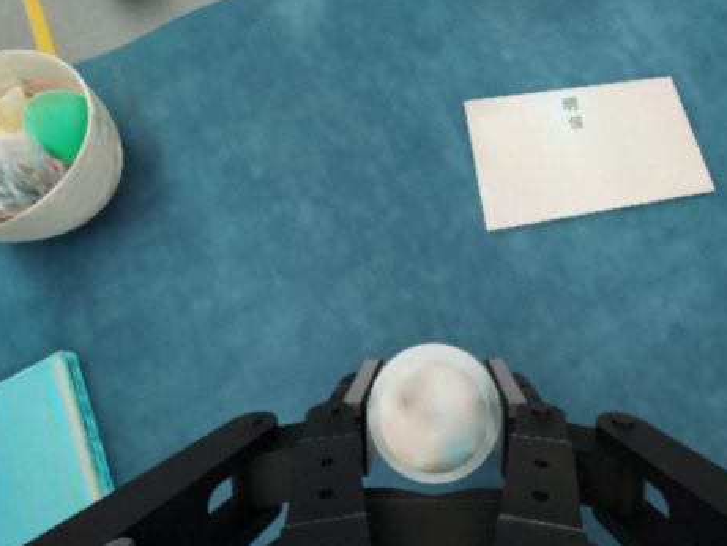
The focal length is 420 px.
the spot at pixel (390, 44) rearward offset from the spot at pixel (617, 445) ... 0.212 metres
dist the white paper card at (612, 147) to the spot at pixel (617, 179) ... 0.022 metres
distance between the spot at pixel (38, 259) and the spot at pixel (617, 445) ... 0.339 metres
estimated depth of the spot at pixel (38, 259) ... 0.299 metres
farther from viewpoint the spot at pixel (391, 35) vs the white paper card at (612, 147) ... the spot at pixel (391, 35)
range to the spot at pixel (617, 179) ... 0.239 metres
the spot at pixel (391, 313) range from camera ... 0.247 metres
